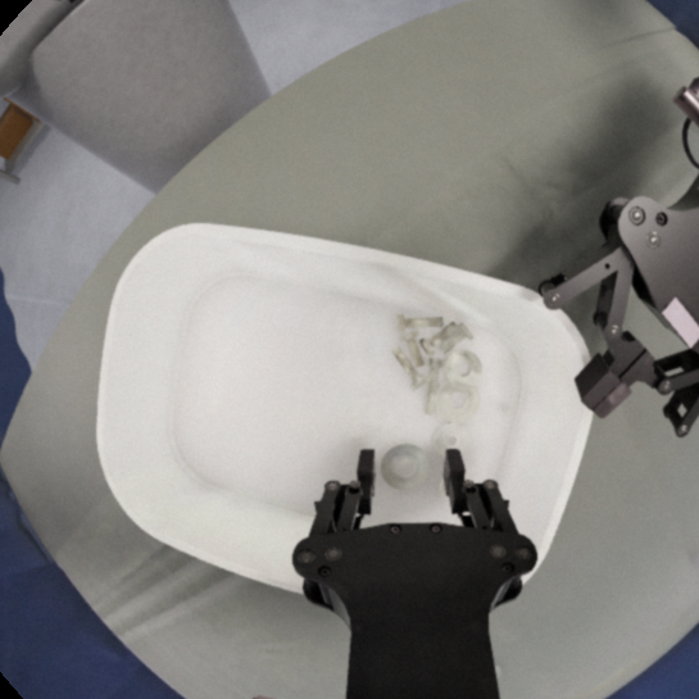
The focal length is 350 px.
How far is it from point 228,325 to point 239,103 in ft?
0.62

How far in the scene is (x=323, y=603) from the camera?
0.11 meters

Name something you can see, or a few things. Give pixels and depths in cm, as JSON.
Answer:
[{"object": "small washer", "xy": [457, 418], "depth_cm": 18.8}]

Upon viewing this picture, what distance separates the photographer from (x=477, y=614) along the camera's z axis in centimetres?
8.1

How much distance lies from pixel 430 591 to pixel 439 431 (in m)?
0.10

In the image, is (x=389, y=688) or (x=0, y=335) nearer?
(x=389, y=688)

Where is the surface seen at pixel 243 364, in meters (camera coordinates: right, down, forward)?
(-0.066, 0.009, 0.208)

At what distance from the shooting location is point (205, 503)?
189mm

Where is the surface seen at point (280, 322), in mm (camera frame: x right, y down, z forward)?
(-41, -16, 205)

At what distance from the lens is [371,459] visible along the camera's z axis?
16.6cm

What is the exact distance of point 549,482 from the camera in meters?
0.14

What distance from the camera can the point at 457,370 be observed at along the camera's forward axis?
0.19 m

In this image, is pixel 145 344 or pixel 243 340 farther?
pixel 243 340

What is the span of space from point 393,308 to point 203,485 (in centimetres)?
16.7

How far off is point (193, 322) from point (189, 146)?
147 millimetres

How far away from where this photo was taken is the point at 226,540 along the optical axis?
160 mm

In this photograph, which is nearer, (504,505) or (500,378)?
(504,505)

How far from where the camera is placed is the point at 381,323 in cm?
19.8
